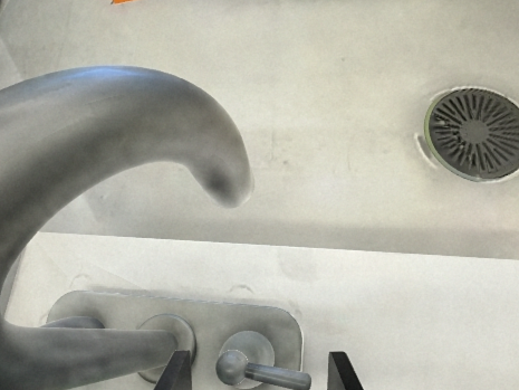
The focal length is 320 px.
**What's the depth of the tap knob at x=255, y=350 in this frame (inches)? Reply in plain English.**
The tap knob at x=255, y=350 sits about 5.8 inches away.

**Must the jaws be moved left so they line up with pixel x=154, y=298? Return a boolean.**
True

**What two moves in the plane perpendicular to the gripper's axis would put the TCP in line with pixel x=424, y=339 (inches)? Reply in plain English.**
Go 3.7 inches to the right and 0.6 inches down.

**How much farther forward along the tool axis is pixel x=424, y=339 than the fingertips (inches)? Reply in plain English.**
1.9 inches more.

